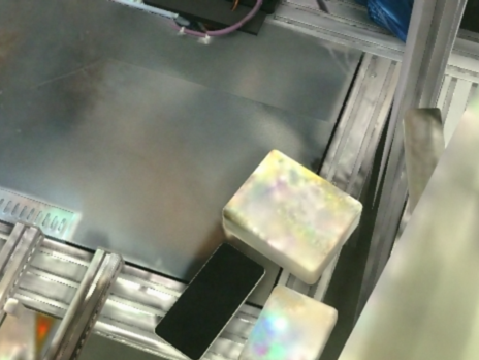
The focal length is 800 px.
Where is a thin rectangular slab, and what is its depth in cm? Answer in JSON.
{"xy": [200, 328], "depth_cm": 96.5}
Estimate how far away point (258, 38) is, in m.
1.169
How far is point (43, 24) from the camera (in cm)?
116.8
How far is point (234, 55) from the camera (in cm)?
115.5
